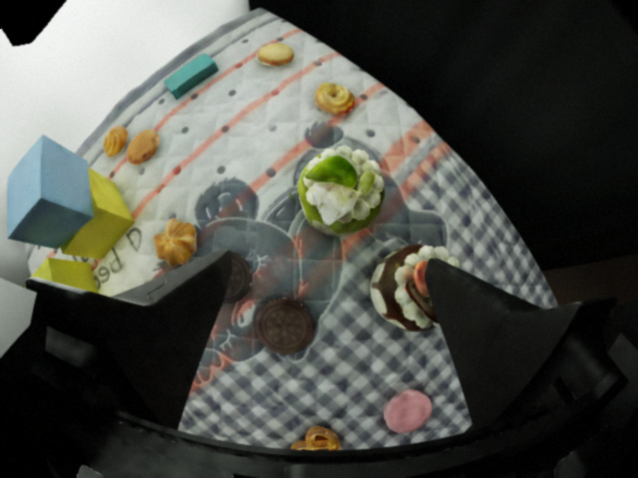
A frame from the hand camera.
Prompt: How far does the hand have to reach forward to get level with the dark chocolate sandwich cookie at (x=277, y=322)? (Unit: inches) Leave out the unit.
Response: 2.4

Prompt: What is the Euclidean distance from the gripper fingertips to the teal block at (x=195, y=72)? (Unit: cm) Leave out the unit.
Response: 27.2

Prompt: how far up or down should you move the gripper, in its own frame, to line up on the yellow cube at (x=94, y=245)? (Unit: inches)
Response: 1.0 down

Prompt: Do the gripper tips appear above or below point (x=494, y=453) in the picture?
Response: above

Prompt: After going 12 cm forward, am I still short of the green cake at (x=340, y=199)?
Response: no

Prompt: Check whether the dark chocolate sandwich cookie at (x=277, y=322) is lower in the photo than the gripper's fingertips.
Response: yes

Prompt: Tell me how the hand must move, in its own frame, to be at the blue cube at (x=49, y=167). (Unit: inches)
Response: 7.9 left, 2.2 up and 1.2 forward

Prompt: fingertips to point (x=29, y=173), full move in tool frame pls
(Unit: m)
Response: 0.217 left, 0.057 up and 0.018 forward

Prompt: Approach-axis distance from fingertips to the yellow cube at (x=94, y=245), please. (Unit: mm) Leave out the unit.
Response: 72

